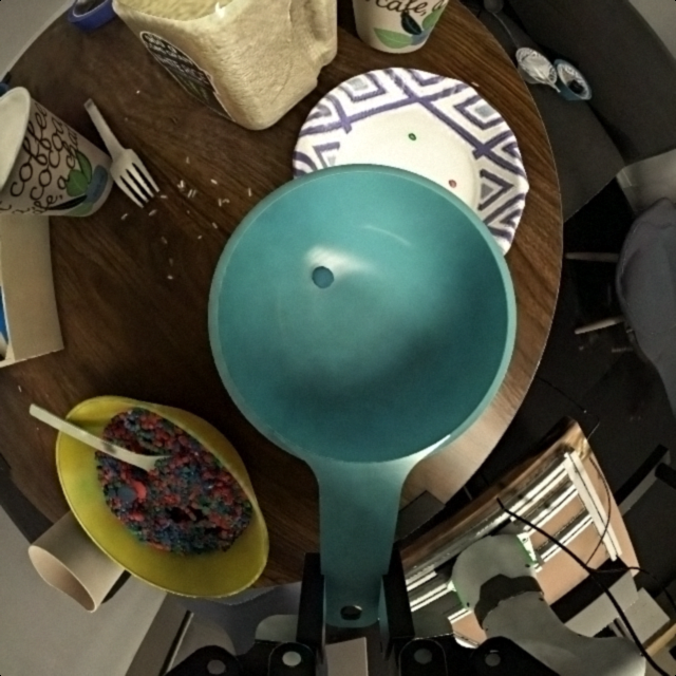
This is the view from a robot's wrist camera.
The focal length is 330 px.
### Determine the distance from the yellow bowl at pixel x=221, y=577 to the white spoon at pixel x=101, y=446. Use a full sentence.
distance from the yellow bowl at pixel x=221, y=577 to the white spoon at pixel x=101, y=446 is roughly 5.3in

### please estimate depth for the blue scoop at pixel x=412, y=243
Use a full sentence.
Looking through the camera, the blue scoop at pixel x=412, y=243 is about 4.1in away.

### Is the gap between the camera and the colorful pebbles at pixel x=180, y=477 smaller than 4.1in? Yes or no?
No

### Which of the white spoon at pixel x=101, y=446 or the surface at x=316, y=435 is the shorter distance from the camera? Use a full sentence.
Comparing how far the white spoon at pixel x=101, y=446 and the surface at x=316, y=435 are from the camera, the nearer is the surface at x=316, y=435.

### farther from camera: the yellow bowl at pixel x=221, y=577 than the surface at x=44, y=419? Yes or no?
Yes

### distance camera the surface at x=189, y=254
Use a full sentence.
The picture puts the surface at x=189, y=254 at a depth of 8.5in.

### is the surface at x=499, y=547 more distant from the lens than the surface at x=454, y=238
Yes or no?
Yes

